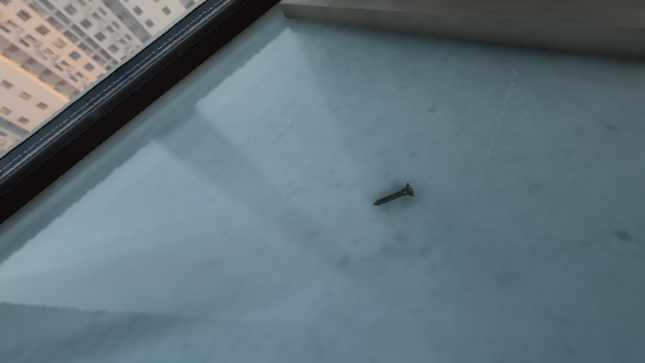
Q1. Depth-wise, the screw near x=396, y=194 or point x=72, y=149: which comes first?
[1] the screw near x=396, y=194
[2] point x=72, y=149
A1. 1

Q2. How far does point x=280, y=56 lie from the point of view of this shot?
[1] 36.6 inches
[2] 10.4 inches
[3] 19.5 inches
[4] 5.5 inches
A2. 2

Q3. Distance of point x=214, y=199 from the lens?
[1] 7.5 inches
[2] 13.7 inches
A3. 1

Q4. distance camera point x=336, y=172
[1] 9.8 inches
[2] 6.5 inches
A4. 2

